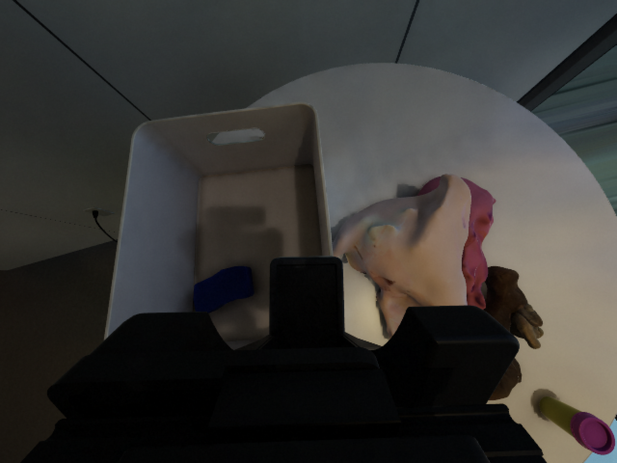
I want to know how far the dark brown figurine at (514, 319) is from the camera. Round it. 32 centimeters
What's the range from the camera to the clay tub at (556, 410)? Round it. 30 centimeters
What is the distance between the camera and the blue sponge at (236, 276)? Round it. 36 centimeters
